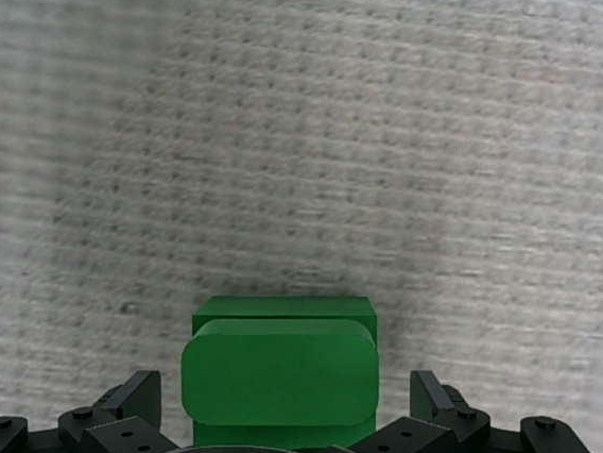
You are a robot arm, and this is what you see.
Question: Could you estimate how far the point at column 74, row 389 is from the camera, in inches? Number only.
Answer: 9.1

Question: What's the 3D distance the point at column 241, row 406 to the point at column 259, row 441, in inches? Number only.
Answer: 1.1

Question: The point at column 241, row 406 or the point at column 314, row 164, which one's closer?
Answer: point at column 241, row 406

Question: distance camera the point at column 85, row 219
(Unit: inches) Number only.
Answer: 8.9

